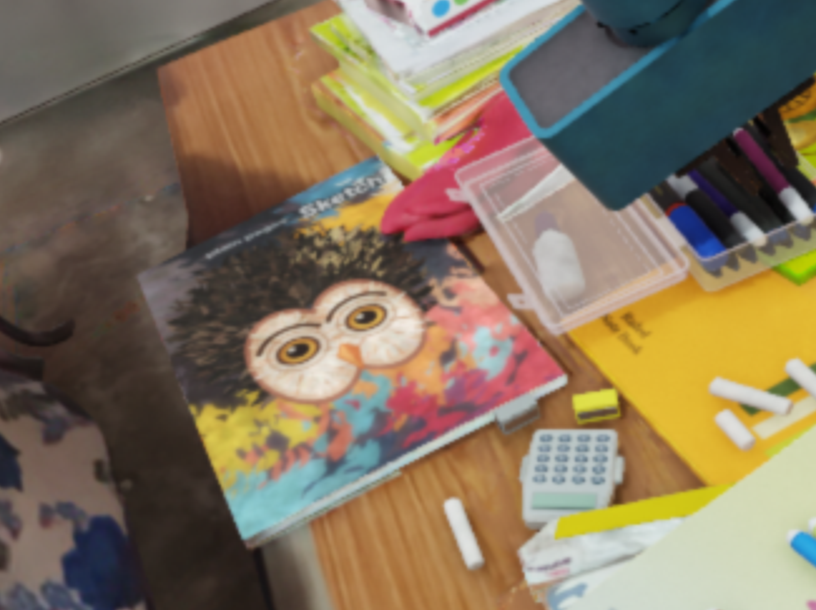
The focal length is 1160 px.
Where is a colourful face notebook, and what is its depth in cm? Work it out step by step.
Pixel: (335, 302)
Opposite edges: (191, 412), (472, 268)
Apparent size = √((472 − 191)² + (412 − 268)²) = 316 px
Actual size ≈ 18.9 cm
Distance = focal length × actual size / apparent size = 1160 × 18.9 / 316 = 69.4 cm
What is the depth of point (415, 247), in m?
0.729
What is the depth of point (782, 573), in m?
0.412
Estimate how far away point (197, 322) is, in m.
0.744
